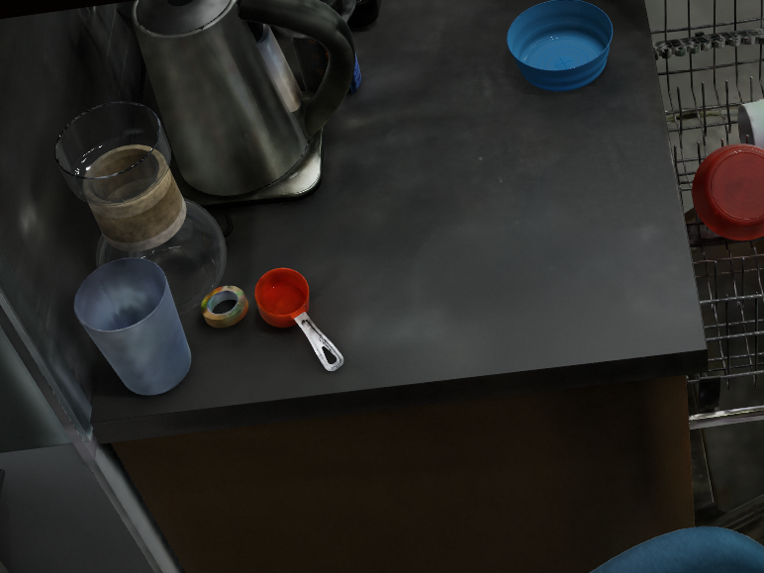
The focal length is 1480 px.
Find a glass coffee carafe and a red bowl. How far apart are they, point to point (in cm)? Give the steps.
Glass coffee carafe: pixel (90, 149), depth ≈ 144.9 cm
Red bowl: pixel (732, 184), depth ≈ 176.0 cm
Offset in the image plane ≈ 67.8 cm
Depth offset = 176.0 - 144.9 = 31.1 cm
Distance = √(offset in the image plane² + depth offset²) = √(67.8² + 31.1²) = 74.6 cm
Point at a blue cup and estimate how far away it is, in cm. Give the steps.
Position in the image: (136, 348)
Edges: (109, 262), (153, 394)
Size in the image = √((153 - 109)² + (394 - 262)²) = 139 px
True size ≈ 13.7 cm
Depth = focal length × true size / size in the image = 1480 × 13.7 / 139 = 145.9 cm
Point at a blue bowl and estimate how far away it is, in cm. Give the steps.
Position in the image: (568, 37)
Edges: (507, 45), (609, 45)
Size in the image = 609 - 507 = 102 px
True size ≈ 11.6 cm
Depth = focal length × true size / size in the image = 1480 × 11.6 / 102 = 168.3 cm
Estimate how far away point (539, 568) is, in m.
1.747
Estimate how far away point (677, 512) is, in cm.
167.4
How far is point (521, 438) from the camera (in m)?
1.545
